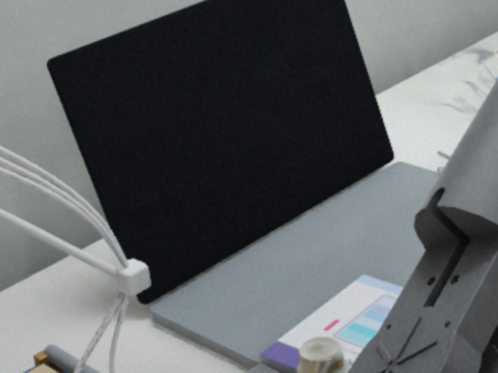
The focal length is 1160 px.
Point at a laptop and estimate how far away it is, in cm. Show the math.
Position in the image: (201, 86)
Edges: (186, 6), (271, 231)
Span in pixels = √((271 - 186)² + (231 - 6)²) = 241 px
Actual span ≈ 28.7 cm
Distance = focal length · actual span / span in pixels = 1160 · 28.7 / 241 = 138.1 cm
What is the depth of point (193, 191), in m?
1.328
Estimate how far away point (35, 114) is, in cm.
137.3
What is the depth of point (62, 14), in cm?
136.7
